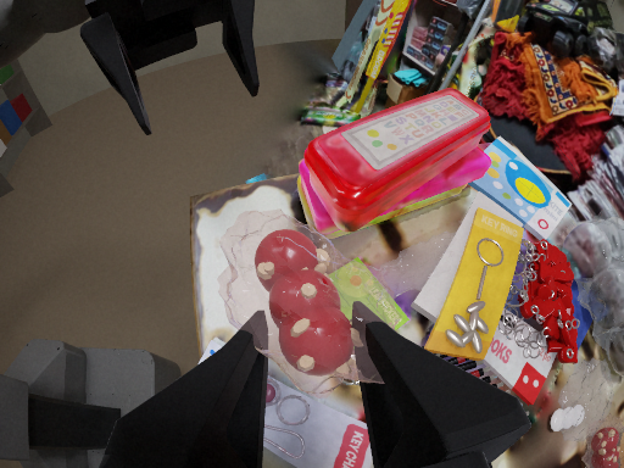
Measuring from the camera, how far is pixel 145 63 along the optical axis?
0.527 ft

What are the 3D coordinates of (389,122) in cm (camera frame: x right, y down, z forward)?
(6.3, -9.1, 21.6)

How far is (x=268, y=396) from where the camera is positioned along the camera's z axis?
185 millimetres

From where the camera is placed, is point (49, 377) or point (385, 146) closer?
point (385, 146)

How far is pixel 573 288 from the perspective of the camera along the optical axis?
22.4 cm

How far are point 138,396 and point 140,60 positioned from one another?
32.80 inches

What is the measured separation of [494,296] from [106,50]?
331mm

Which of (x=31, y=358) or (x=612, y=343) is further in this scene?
(x=31, y=358)

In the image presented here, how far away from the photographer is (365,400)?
0.09 meters

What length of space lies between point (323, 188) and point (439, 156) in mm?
100

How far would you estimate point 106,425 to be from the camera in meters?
0.50

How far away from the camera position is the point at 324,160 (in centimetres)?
19.0

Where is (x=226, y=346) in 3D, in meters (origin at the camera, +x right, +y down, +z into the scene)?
(-0.025, 0.033, 0.077)

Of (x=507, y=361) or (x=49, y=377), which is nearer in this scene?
(x=507, y=361)

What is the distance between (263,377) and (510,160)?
0.41m

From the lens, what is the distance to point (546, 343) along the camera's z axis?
0.19 metres

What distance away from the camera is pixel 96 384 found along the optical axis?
61.6 cm
